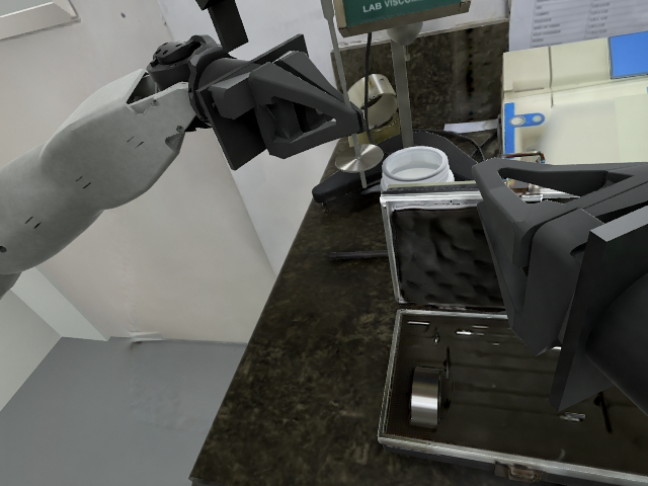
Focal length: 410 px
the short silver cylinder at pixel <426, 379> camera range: 33.1 centimeters
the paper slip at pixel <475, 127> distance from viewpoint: 70.9 centimeters
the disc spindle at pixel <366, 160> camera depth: 27.9 centimeters
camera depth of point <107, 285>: 153.7 centimeters
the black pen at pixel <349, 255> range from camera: 53.2 centimeters
